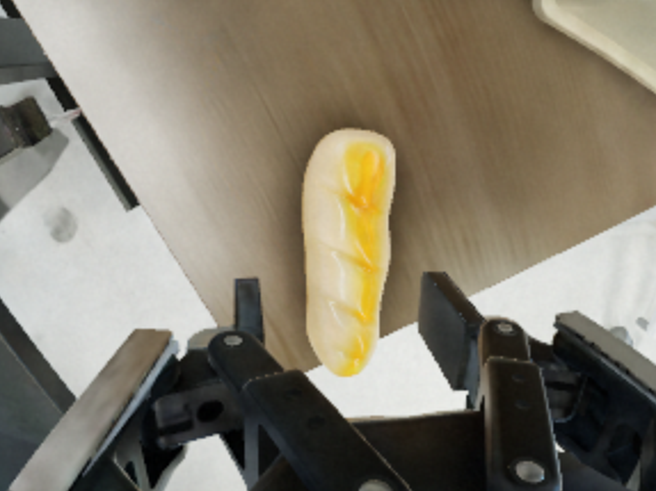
What is the direct line distance between point (186,366) and the bread loaf located at (339,268) in millimetres?
Looks like 89 mm.
Is point (398,396) set back farther from the camera than the bread loaf located at (339,268)?
Yep.
How far do you reckon point (5,457) is from point (433,220) in millimetres?
222 mm or so.
What is the distance between the camera and point (5,457) in millimetres?
Point (5,457) sits about 204 mm away.
From the camera, how far is point (129,44) in millimetres?
About 179 mm.
Which has the larger distance to the camera, point (218,300) or point (186,366)?
It's point (218,300).
